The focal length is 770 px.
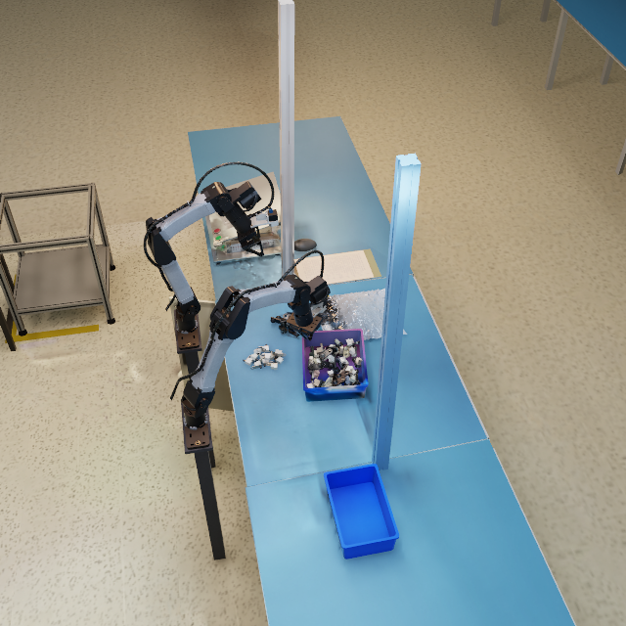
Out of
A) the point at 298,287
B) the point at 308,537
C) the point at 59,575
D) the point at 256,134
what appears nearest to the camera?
the point at 308,537

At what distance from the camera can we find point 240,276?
2.89m

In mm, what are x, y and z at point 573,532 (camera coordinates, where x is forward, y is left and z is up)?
(3006, -1018, -858)

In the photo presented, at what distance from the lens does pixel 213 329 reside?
2185 millimetres

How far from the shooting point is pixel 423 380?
98.98 inches

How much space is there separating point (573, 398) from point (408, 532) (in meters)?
1.67

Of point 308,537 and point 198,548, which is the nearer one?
point 308,537

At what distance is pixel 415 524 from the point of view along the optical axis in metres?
2.13

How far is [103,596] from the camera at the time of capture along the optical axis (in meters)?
2.83

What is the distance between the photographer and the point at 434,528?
2.12m

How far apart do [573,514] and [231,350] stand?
1.54 meters

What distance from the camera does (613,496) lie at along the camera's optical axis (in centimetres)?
312.3

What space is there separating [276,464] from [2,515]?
142.5 centimetres

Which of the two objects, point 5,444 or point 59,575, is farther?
point 5,444

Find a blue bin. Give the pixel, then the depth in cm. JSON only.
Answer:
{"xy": [368, 524], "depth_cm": 213.0}

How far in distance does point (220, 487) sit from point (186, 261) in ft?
4.85

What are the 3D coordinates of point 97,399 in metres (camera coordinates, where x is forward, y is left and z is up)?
(3.503, 0.982, -0.394)

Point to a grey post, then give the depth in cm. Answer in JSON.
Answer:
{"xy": [286, 90], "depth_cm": 229.2}

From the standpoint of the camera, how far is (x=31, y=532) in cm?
301.6
